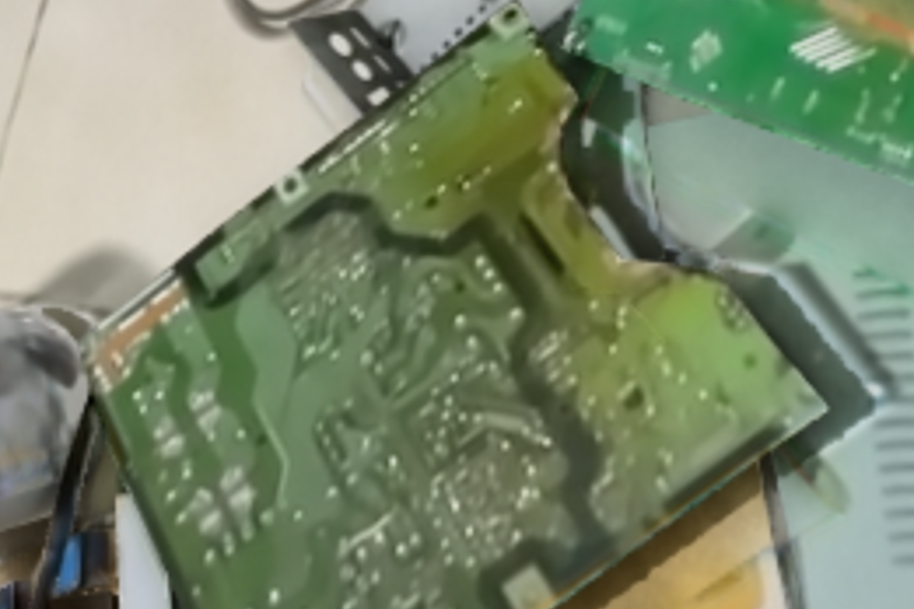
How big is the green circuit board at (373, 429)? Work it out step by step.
Real size ≈ 20.1 cm
Opposite edges: (171, 583), (612, 248)
Size in the image = √((612 - 171)² + (583 - 248)²) = 554 px
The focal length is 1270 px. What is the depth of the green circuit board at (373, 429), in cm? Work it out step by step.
Distance from the camera = focal length · real size / size in the image = 1270 · 20.1 / 554 = 46.1 cm
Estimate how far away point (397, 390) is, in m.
0.45
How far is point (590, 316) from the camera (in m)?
0.43
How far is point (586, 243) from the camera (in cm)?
43.4
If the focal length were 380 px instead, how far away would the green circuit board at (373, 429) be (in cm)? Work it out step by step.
Distance from the camera = focal length · real size / size in the image = 380 · 20.1 / 554 = 13.8 cm
